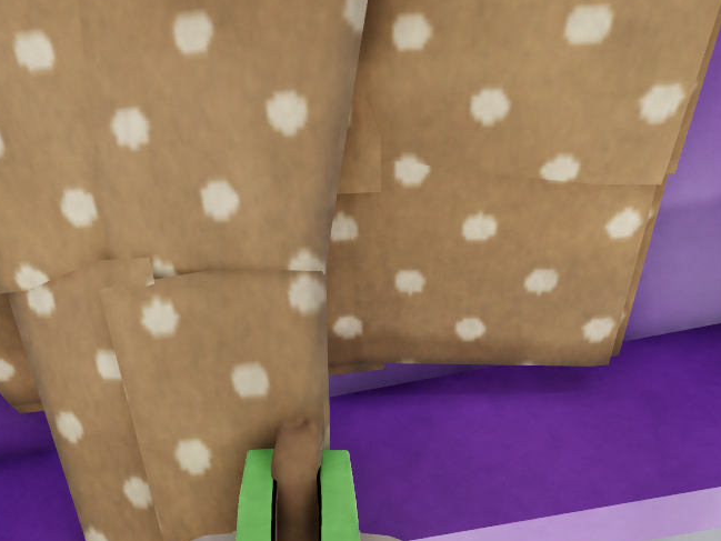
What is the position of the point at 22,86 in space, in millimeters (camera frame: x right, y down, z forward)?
(-75, -41, 132)

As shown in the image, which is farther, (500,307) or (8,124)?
(500,307)

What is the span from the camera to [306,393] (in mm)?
151

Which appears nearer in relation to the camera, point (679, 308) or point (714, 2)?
point (714, 2)

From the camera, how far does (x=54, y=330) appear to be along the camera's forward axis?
0.510ft

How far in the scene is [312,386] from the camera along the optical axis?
0.493ft

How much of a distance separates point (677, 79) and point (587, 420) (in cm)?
11.3

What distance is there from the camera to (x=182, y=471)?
0.155 metres

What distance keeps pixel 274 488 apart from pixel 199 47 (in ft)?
0.317

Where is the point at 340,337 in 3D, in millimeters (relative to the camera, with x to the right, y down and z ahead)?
(-7, 21, 197)

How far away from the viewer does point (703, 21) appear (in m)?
0.134

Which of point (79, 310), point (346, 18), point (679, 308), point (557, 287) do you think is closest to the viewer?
point (346, 18)

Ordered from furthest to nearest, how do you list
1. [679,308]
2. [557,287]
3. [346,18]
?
1. [679,308]
2. [557,287]
3. [346,18]

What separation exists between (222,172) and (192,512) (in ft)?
0.285

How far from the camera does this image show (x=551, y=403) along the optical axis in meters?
0.219

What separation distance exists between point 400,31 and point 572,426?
13.8cm

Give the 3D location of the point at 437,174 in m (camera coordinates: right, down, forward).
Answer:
(0.019, -0.024, 0.162)

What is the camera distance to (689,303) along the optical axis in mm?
231

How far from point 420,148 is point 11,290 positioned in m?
0.110

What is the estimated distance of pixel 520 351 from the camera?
0.649 feet

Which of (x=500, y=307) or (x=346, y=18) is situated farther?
(x=500, y=307)

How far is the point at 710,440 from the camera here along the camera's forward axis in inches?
7.95

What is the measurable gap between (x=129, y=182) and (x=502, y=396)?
14.6 centimetres
